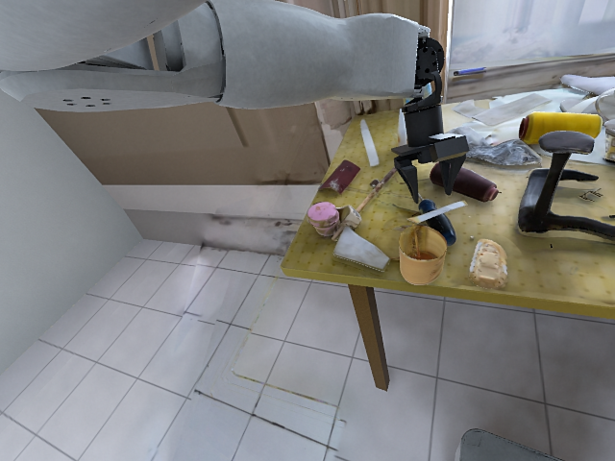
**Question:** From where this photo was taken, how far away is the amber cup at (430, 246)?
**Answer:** Depth: 48.1 centimetres.

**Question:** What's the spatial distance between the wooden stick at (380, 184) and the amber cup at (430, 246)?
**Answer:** 23.0 centimetres

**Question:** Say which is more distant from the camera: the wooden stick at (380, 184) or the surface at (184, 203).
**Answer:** Looks like the surface at (184, 203).

